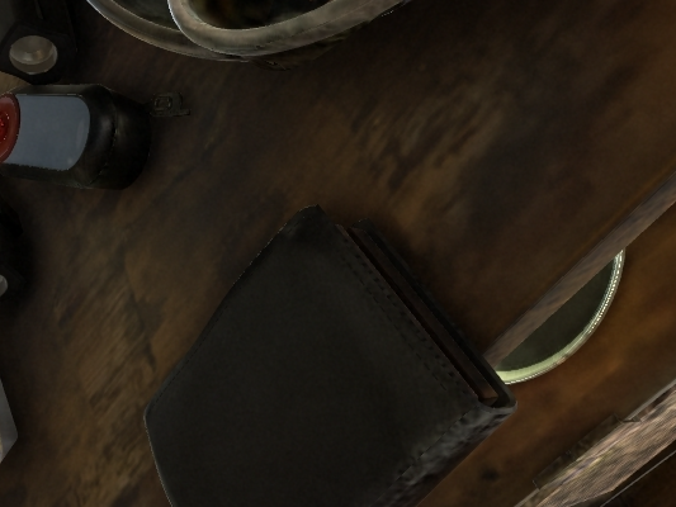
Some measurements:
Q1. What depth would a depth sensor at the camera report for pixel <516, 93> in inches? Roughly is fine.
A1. about 8 inches

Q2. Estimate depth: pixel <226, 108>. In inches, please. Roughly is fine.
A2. about 10 inches

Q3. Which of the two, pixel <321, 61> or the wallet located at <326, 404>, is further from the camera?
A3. pixel <321, 61>

